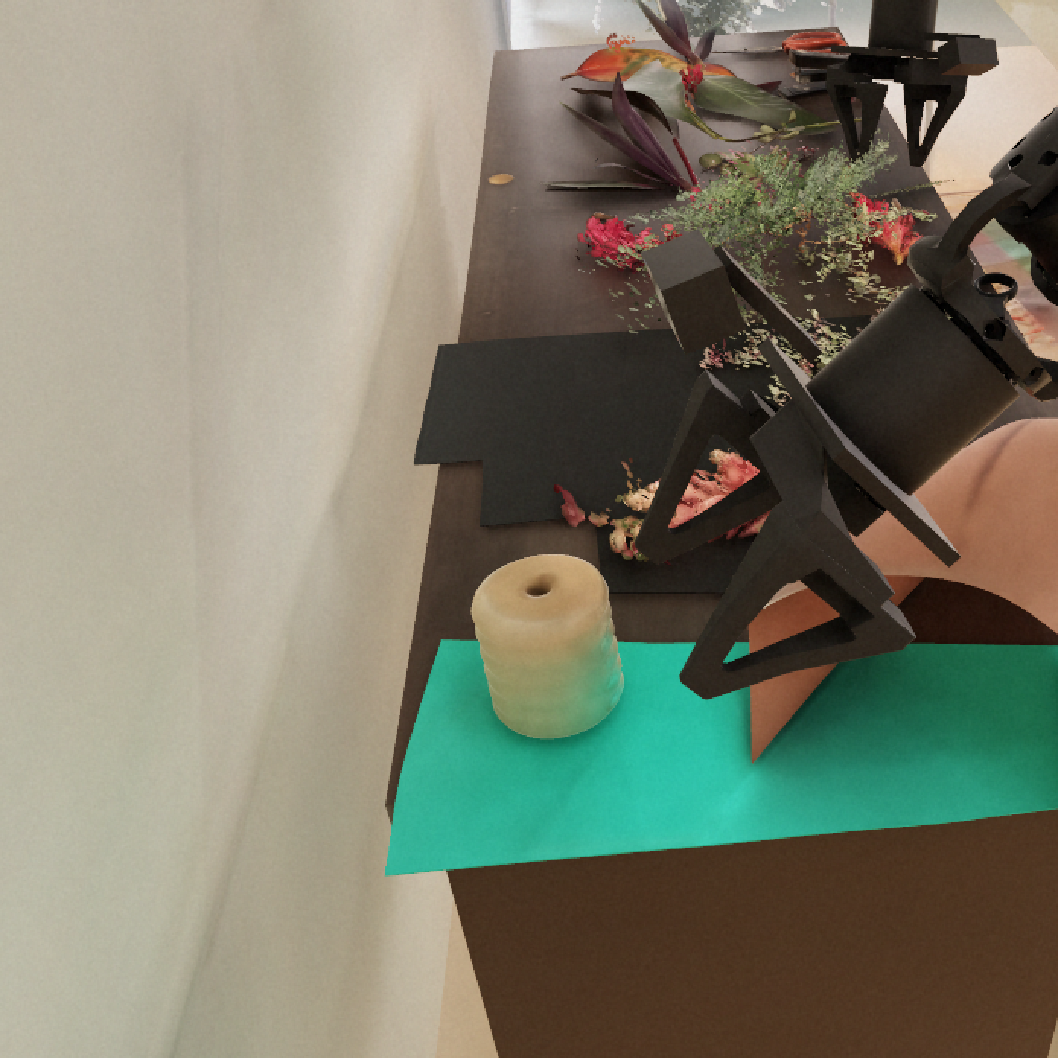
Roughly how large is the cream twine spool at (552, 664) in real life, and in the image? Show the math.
Physical size ≈ 10.0 cm
Endpoints: (531, 557), (567, 736)
Apparent size = √((567 - 531)² + (736 - 557)²) = 183 px
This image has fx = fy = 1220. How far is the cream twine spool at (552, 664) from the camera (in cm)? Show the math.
Distance = focal length × physical size / apparent size = 1220 × 10.0 / 183 = 66.7 cm
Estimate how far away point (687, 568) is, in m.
0.79
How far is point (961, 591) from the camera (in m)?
0.76
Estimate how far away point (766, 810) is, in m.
0.63
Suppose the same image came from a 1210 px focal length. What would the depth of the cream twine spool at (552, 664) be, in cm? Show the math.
Distance = focal length × physical size / apparent size = 1210 × 10.0 / 183 = 66.1 cm
